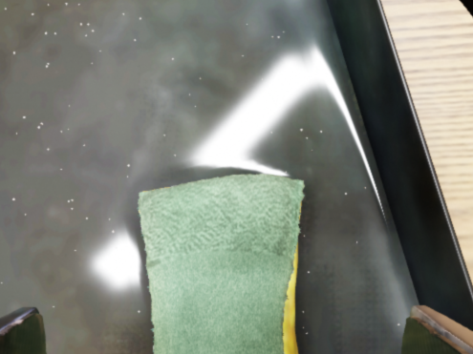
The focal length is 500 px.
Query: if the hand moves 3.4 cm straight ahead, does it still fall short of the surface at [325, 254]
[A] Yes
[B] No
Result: A
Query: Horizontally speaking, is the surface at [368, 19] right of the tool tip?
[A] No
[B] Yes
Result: B
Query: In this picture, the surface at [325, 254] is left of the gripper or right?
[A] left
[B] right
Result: B
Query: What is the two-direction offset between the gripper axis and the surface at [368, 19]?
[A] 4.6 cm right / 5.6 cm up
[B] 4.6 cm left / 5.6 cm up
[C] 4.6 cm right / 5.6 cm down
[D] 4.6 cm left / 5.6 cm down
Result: A
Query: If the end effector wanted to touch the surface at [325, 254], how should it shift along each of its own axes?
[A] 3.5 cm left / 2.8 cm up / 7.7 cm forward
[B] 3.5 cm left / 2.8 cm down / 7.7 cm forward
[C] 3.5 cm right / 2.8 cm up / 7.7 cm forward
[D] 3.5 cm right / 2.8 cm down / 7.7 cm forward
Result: D
